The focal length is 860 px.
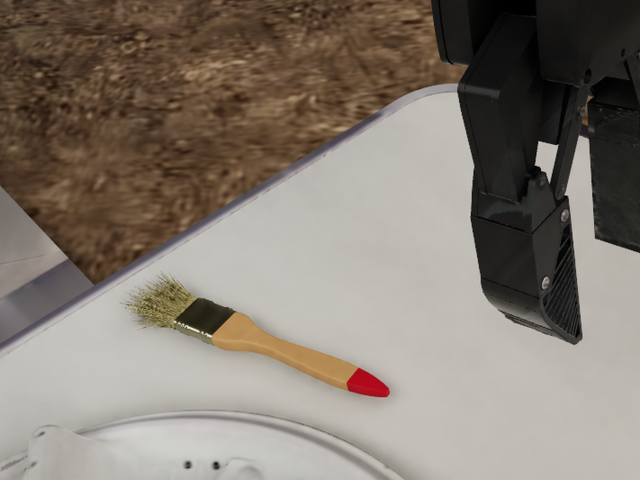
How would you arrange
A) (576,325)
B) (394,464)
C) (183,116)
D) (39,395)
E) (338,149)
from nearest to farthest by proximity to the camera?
1. (576,325)
2. (394,464)
3. (39,395)
4. (338,149)
5. (183,116)

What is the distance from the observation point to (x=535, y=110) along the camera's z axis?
0.278 meters

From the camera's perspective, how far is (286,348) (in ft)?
1.444

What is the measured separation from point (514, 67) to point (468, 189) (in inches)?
10.75

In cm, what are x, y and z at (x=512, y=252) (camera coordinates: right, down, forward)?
(6.6, 0.4, 29.2)

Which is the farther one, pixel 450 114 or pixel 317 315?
pixel 450 114

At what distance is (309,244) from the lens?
20.28 inches

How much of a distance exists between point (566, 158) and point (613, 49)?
0.040 meters

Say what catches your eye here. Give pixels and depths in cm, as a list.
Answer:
- brush (196, 315): 47.3 cm

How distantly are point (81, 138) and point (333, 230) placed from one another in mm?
1731

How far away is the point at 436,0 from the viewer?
0.269 metres

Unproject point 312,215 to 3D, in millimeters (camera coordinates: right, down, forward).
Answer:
(-4, -15, 536)

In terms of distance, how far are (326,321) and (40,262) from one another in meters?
1.356

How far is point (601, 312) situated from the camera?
16.74 inches

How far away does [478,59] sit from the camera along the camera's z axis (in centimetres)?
26.3

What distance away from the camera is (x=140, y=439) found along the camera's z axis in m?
0.406

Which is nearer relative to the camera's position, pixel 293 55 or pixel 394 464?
pixel 394 464

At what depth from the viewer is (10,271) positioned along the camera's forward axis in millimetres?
1701
